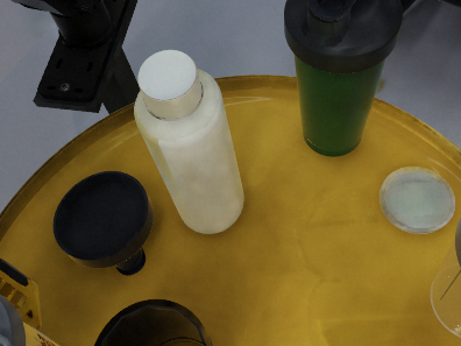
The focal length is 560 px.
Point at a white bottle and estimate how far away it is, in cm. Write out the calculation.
Location: (212, 174)
Edges: (158, 170), (231, 141)
Apparent span = √((231 − 158)² + (170 − 141)²) = 79 px
Physical span ≈ 6.6 cm
Depth = focal length × physical span / apparent span = 560 × 6.6 / 79 = 46.8 cm
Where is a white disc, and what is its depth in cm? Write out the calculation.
Location: (427, 198)
Edges: (379, 200), (455, 200)
Apparent span = 455 − 379 = 76 px
Physical span ≈ 7.3 cm
Depth = focal length × physical span / apparent span = 560 × 7.3 / 76 = 53.8 cm
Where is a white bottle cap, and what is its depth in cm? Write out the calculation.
Location: (172, 90)
Edges: (159, 52), (181, 117)
Apparent span = √((181 − 159)² + (117 − 52)²) = 69 px
Physical span ≈ 5.0 cm
Depth = focal length × physical span / apparent span = 560 × 5.0 / 69 = 40.6 cm
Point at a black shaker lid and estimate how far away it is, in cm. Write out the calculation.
Location: (116, 234)
Edges: (93, 267), (114, 171)
Apparent span = √((114 − 93)² + (267 − 171)²) = 98 px
Physical span ≈ 9.7 cm
Depth = focal length × physical span / apparent span = 560 × 9.7 / 98 = 55.4 cm
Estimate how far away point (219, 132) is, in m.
0.432
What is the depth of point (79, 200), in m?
0.571
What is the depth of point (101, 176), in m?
0.571
